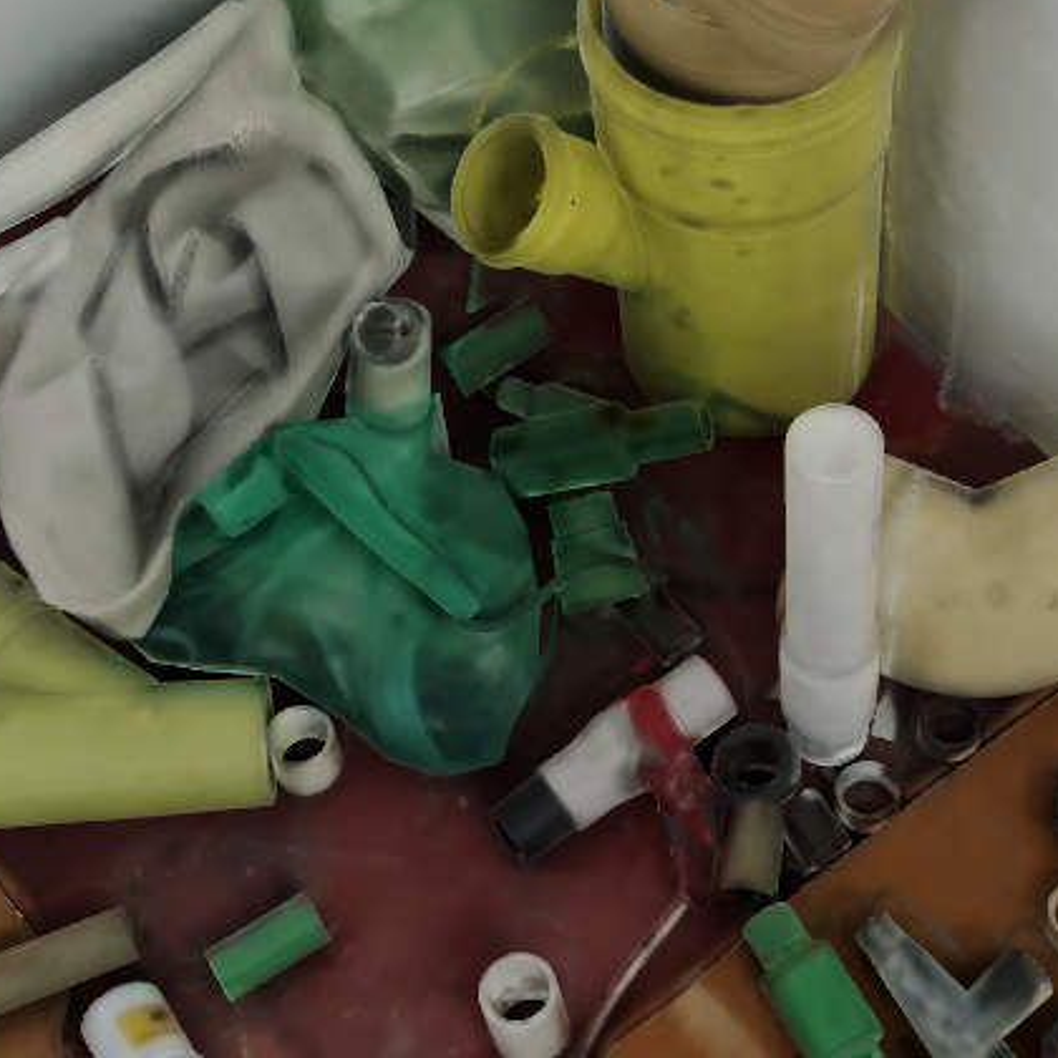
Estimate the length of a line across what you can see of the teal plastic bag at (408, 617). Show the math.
True span ≈ 14.3 cm
Edge pixels: (222, 469), (521, 708)
Span in pixels = sqrt((521 - 222)^2 + (708 - 469)^2) = 383 px
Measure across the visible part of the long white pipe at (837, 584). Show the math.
True span ≈ 3.1 cm
Edge pixels: (786, 583), (876, 585)
Span in pixels = sqrt((876 - 786)^2 + (585 - 583)^2) = 90 px
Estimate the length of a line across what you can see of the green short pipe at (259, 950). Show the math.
True span ≈ 4.2 cm
Edge pixels: (216, 977), (319, 914)
Span in pixels = sqrt((319 - 216)^2 + (977 - 914)^2) = 121 px
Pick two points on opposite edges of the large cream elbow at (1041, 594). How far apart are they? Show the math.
True span ≈ 8.2 cm
Edge pixels: (1025, 468), (1054, 684)
Span in pixels = sqrt((1054 - 1025)^2 + (684 - 468)^2) = 218 px
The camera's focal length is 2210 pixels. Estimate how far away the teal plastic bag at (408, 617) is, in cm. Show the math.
Distance from the camera = focal length * true span / span in pixels = 2210 * 14.3 / 383 = 82.5 cm
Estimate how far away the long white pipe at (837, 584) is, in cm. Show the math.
Distance from the camera = focal length * true span / span in pixels = 2210 * 3.1 / 90 = 76.1 cm
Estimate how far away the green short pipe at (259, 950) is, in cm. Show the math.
Distance from the camera = focal length * true span / span in pixels = 2210 * 4.2 / 121 = 76.7 cm
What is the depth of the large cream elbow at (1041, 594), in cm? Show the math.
Distance from the camera = focal length * true span / span in pixels = 2210 * 8.2 / 218 = 83.1 cm
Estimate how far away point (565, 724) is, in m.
0.866
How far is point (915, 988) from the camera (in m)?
0.763
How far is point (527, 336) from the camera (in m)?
0.938
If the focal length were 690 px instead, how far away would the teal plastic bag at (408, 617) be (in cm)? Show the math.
Distance from the camera = focal length * true span / span in pixels = 690 * 14.3 / 383 = 25.8 cm
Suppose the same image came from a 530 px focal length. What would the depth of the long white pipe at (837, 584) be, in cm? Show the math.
Distance from the camera = focal length * true span / span in pixels = 530 * 3.1 / 90 = 18.3 cm
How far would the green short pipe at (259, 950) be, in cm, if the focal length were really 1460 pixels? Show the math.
Distance from the camera = focal length * true span / span in pixels = 1460 * 4.2 / 121 = 50.7 cm
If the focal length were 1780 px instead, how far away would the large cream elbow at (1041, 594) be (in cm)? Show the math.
Distance from the camera = focal length * true span / span in pixels = 1780 * 8.2 / 218 = 67.0 cm
